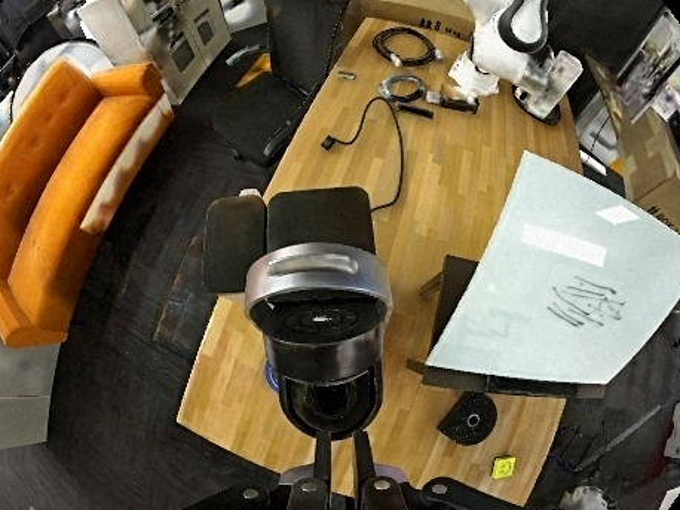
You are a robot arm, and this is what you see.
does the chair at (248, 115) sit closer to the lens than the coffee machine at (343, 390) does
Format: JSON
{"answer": false}
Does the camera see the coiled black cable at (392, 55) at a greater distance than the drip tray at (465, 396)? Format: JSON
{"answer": true}
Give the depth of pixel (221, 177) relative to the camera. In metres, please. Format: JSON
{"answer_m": 1.558}
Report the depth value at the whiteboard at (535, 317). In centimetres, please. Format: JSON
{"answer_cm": 29.2}
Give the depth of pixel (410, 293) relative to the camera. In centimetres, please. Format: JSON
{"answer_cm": 60.7}
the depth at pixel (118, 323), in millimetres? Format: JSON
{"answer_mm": 1311}
